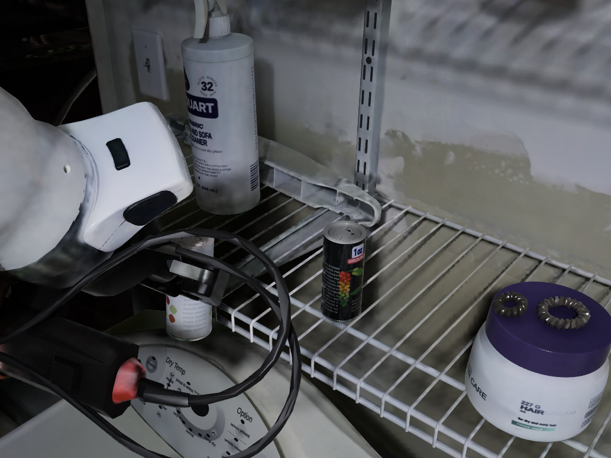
From the lens, the plastic strip located at (x=280, y=161) is about 868 mm away.
The width across the black can works out to 39 mm.
The distance from the plastic strip located at (x=280, y=161) to the black can located at (x=351, y=252) is 302 mm.
